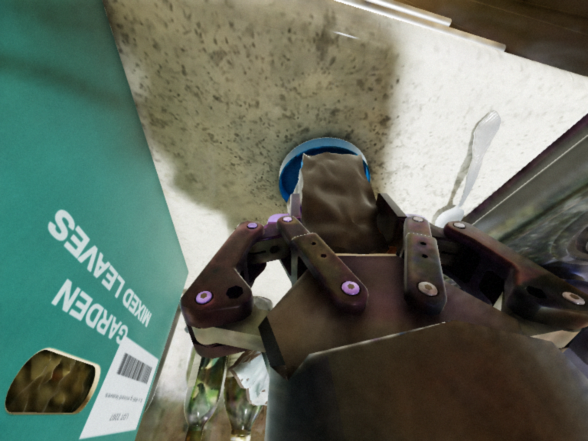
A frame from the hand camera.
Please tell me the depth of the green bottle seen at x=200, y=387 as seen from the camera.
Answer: 43.1 cm.
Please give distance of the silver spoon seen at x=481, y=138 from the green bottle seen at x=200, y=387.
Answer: That's roughly 56.7 cm.
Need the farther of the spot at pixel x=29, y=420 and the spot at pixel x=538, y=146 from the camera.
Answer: That would be the spot at pixel x=538, y=146.
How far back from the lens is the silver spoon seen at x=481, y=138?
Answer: Maybe 21.1 cm.
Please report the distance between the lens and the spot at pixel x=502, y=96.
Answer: I'd say 18.8 cm.
